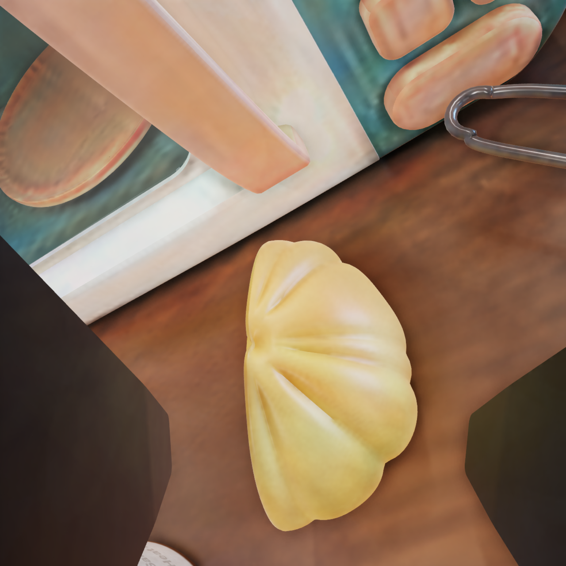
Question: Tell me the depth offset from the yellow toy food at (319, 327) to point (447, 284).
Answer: That's about 38 millimeters.

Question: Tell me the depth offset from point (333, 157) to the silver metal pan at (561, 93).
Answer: That's about -35 millimeters.

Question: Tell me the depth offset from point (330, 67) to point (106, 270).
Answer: That's about 41 millimeters.

